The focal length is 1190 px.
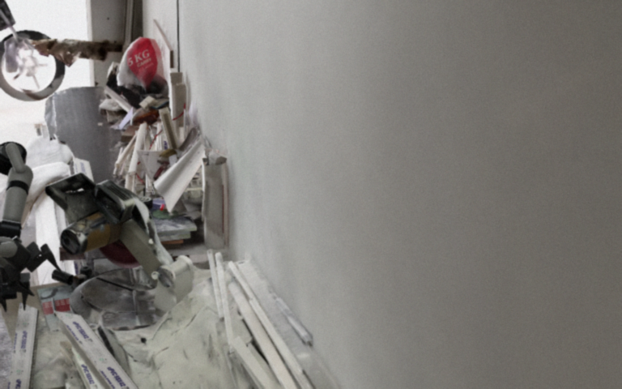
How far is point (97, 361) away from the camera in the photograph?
3.074 m

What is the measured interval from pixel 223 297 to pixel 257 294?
0.584 feet

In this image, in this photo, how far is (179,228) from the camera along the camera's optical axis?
152.71 inches

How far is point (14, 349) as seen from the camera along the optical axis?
132.15 inches

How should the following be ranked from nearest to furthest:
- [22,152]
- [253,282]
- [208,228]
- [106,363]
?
[106,363] → [253,282] → [22,152] → [208,228]

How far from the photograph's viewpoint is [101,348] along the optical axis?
313.8cm

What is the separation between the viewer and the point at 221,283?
11.333ft

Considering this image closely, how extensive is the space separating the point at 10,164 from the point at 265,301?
2.997 feet

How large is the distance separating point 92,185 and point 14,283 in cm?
54.8

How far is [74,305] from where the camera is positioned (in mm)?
3570

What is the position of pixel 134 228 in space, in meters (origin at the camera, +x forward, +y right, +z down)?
(3.490, -0.515, 0.101)

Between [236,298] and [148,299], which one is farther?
[148,299]

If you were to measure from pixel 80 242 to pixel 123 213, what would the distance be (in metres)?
0.148

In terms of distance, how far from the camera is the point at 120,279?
3694 mm

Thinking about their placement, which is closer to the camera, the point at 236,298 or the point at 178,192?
the point at 236,298

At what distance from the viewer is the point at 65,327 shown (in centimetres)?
331.3

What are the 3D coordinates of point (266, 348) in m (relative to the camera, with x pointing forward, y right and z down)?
(2.916, -0.108, 0.377)
